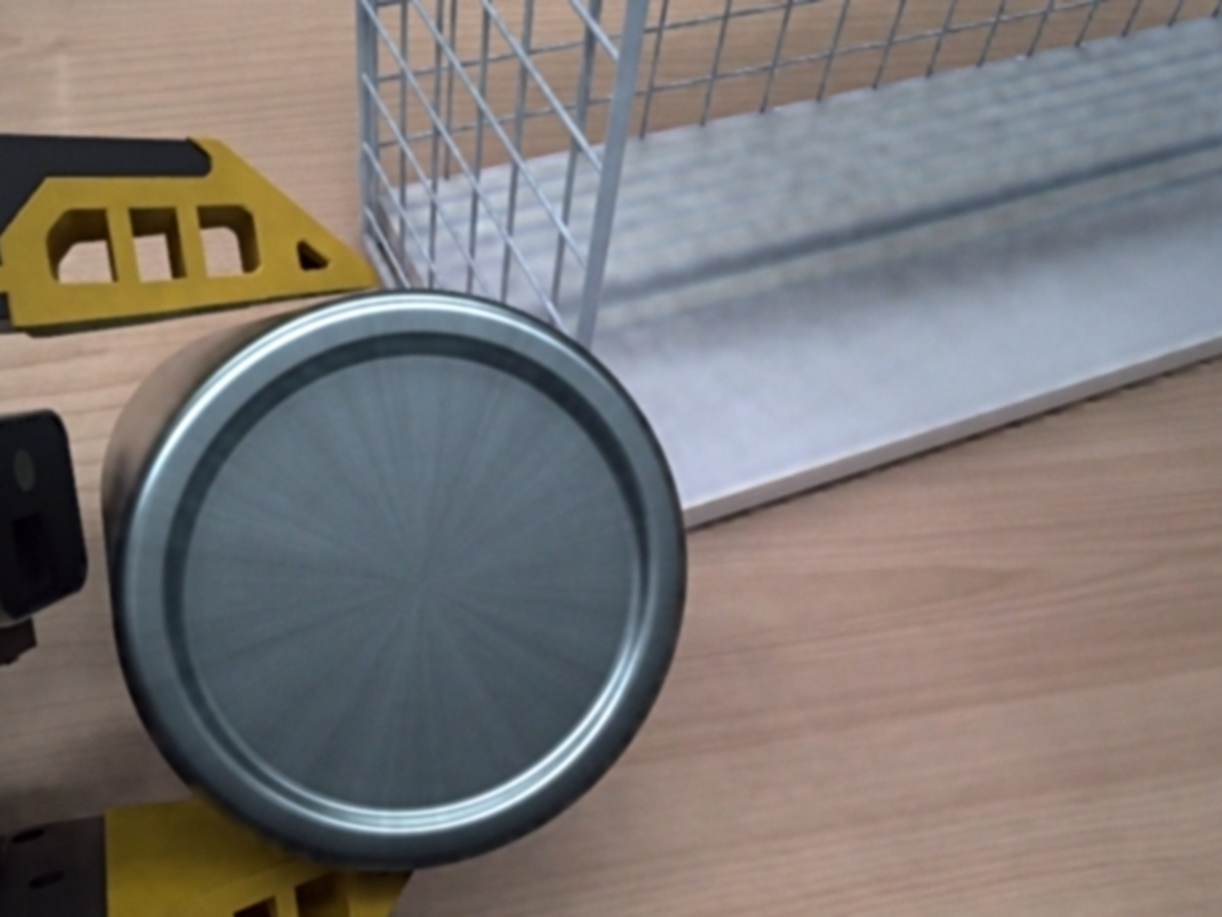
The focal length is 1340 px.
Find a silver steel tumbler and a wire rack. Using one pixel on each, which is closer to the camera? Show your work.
Silver steel tumbler: at (365, 569), depth: about 19.4 cm
Wire rack: at (614, 156), depth: about 26.0 cm
Compare the depths: 19.4 < 26.0
Closer to the camera: silver steel tumbler
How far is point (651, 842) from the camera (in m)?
0.332
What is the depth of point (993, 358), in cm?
42.8
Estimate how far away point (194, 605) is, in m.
0.186
